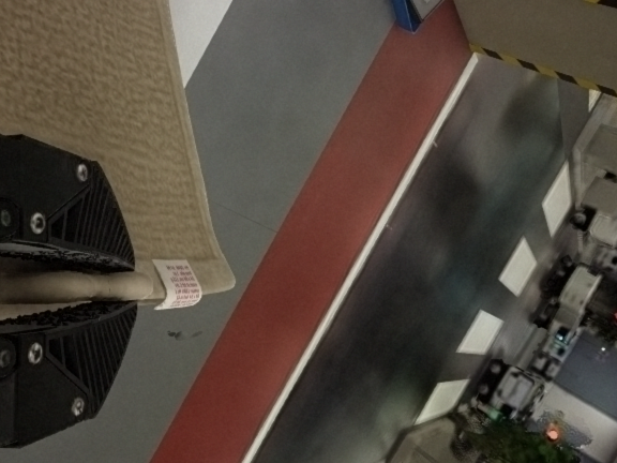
### From this vantage point, how far off is pixel (190, 172) (m)?
0.30

### Figure out whether pixel (124, 158) or pixel (53, 438) is nearer the camera.
pixel (124, 158)

### Does pixel (305, 113) or pixel (11, 432) sit farther from the camera?
pixel (305, 113)

### What's the distance from my viewpoint to pixel (328, 87) (m)?
2.03

